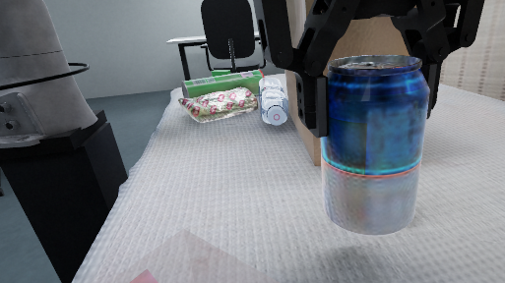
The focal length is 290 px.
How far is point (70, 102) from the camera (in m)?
0.539
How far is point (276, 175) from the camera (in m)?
0.385
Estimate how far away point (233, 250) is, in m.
0.264
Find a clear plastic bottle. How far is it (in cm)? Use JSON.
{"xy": [266, 86], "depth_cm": 62.6}
